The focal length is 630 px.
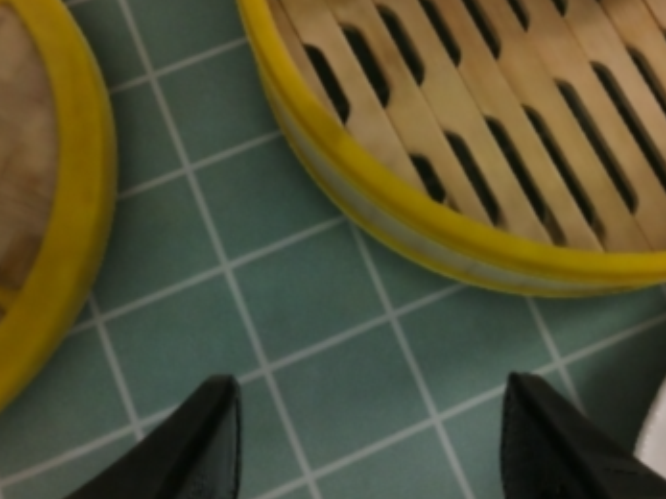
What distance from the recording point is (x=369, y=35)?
210 millimetres

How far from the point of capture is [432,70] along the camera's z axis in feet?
0.681

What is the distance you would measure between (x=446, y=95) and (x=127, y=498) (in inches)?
6.51

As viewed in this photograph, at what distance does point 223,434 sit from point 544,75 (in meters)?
0.162

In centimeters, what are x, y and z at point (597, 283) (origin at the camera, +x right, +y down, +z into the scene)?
(7.1, 0.9, 16.5)

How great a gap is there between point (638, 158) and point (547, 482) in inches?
5.74

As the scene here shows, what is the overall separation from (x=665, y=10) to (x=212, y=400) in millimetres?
200

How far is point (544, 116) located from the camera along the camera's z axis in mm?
204

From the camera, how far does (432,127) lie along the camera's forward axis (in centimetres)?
20.5

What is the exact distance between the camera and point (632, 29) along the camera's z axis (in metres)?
0.207

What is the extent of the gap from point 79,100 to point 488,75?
5.47 inches

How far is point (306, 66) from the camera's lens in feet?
0.688

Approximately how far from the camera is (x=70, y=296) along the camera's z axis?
21.4cm

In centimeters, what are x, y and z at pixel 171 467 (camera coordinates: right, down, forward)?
(-2.0, 2.7, 8.2)

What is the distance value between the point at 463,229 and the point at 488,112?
2.51 inches

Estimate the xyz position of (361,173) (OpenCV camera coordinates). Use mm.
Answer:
(8, -20, 164)

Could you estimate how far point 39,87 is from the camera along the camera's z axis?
8.75 inches

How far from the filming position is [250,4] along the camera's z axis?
0.560ft
